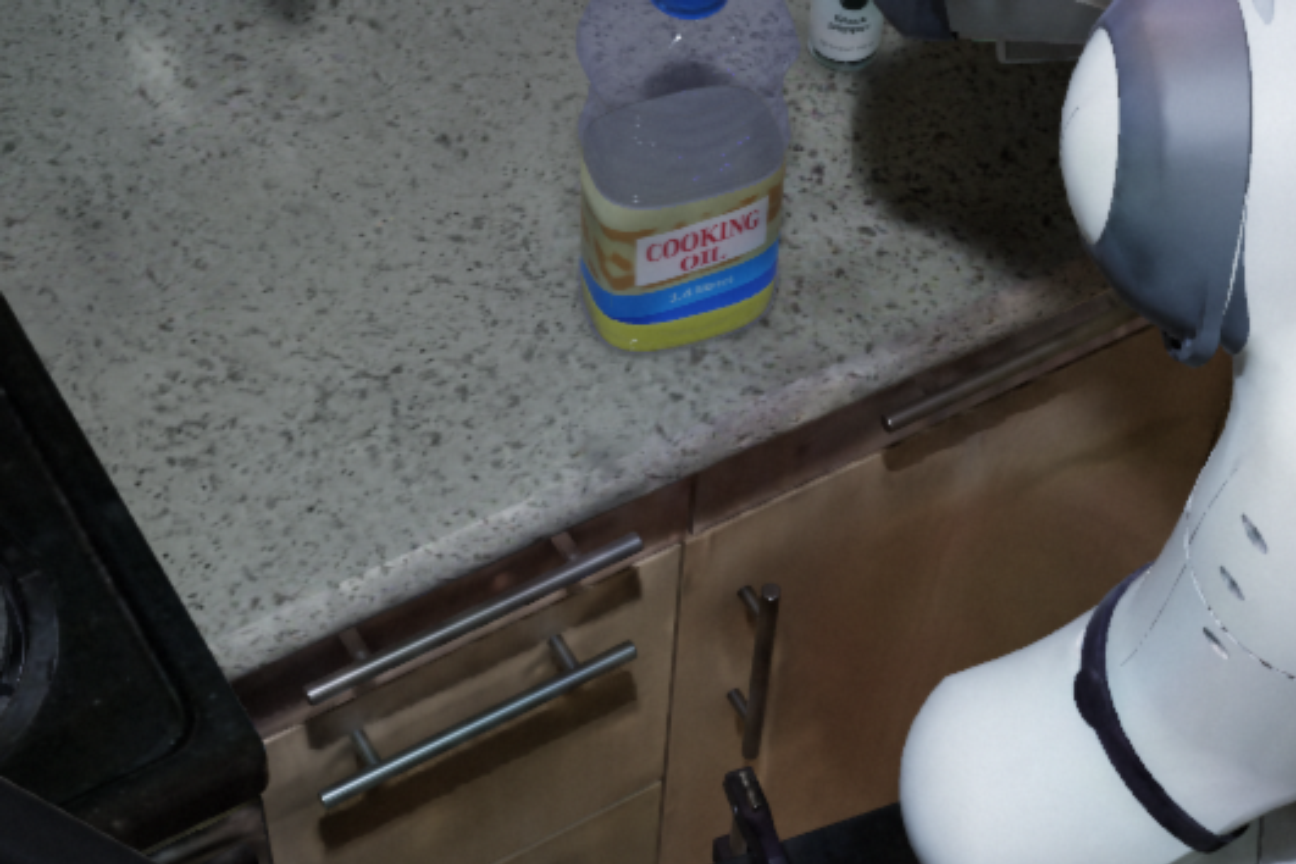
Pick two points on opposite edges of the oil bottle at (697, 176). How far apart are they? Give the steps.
True span ≈ 10.4 cm
Edge pixels: (580, 176), (785, 176)
Apparent span = 785 − 580 = 205 px
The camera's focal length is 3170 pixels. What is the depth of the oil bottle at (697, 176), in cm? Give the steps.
Depth = focal length × true span ÷ apparent span = 3170 × 10.4 ÷ 205 = 160.8 cm
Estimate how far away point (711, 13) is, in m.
1.489
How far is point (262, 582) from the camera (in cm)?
160.8
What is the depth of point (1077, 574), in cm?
217.8
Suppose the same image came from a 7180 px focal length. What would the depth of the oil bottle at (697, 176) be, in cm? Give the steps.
Depth = focal length × true span ÷ apparent span = 7180 × 10.4 ÷ 205 = 364.3 cm
